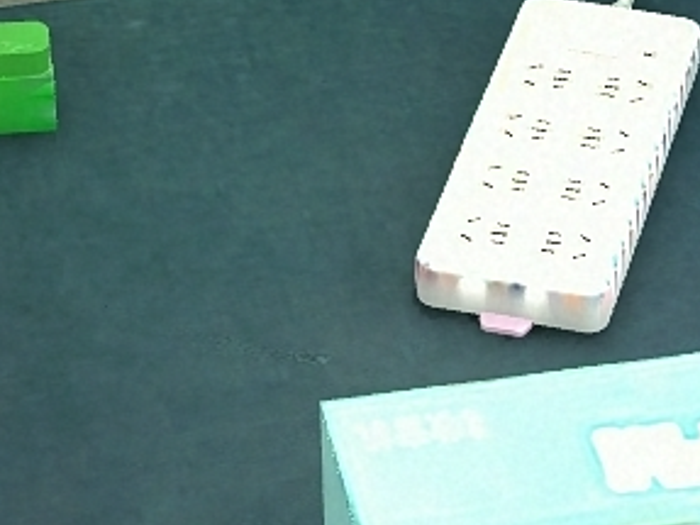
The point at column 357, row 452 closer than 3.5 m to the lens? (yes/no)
yes

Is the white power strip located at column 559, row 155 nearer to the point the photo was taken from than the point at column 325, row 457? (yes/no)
no

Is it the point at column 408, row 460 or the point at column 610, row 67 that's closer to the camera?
The point at column 408, row 460 is in front.

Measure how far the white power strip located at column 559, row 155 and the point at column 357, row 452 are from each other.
~0.42 m

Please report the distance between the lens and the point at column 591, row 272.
1.88 m or so.

